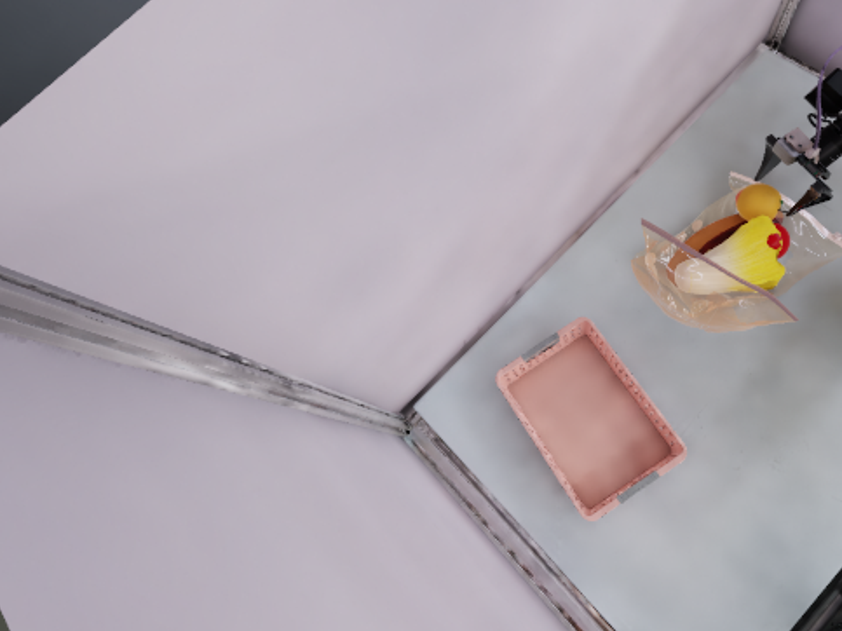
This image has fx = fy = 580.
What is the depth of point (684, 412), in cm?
107.4
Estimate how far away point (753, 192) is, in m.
1.092
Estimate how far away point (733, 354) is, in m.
1.093
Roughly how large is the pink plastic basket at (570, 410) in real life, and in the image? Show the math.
Actual span ≈ 29.4 cm
Edges: (540, 343), (639, 489)
Apparent span = √((639 - 540)² + (489 - 343)²) = 176 px
